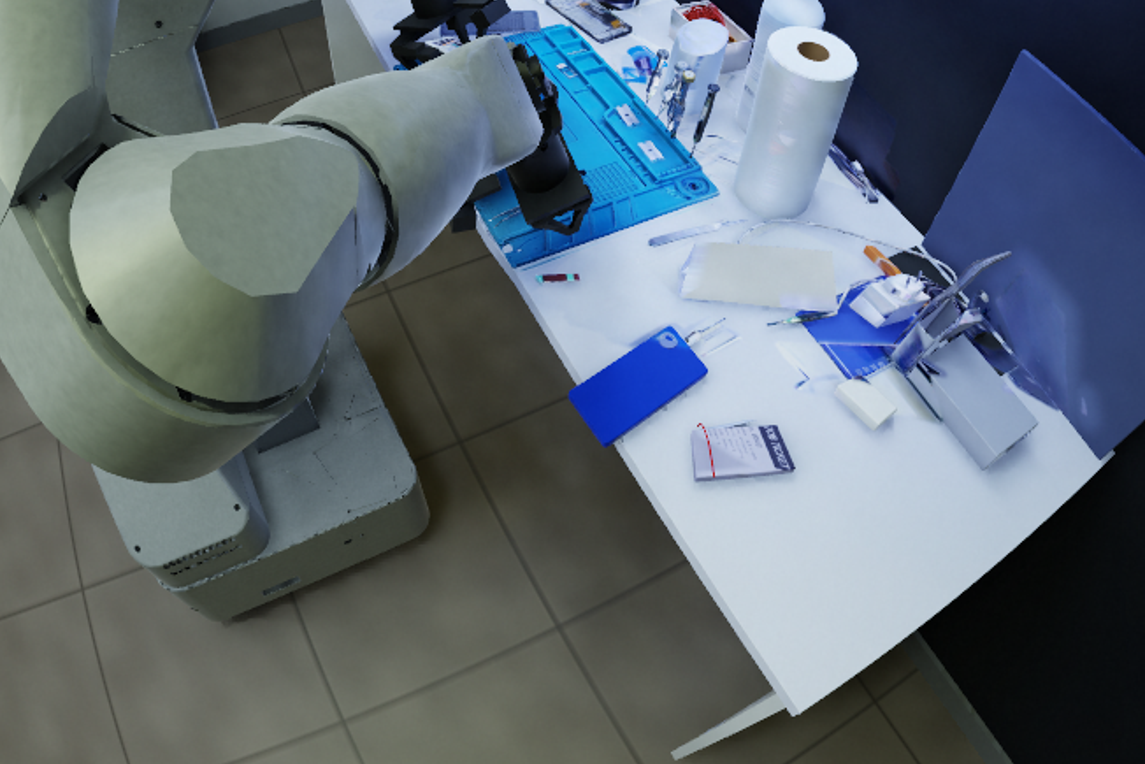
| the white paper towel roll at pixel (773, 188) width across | 10.3 centimetres |
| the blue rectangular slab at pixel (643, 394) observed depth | 80.0 centimetres |
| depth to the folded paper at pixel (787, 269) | 88.0 centimetres |
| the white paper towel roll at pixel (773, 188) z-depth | 95.8 centimetres |
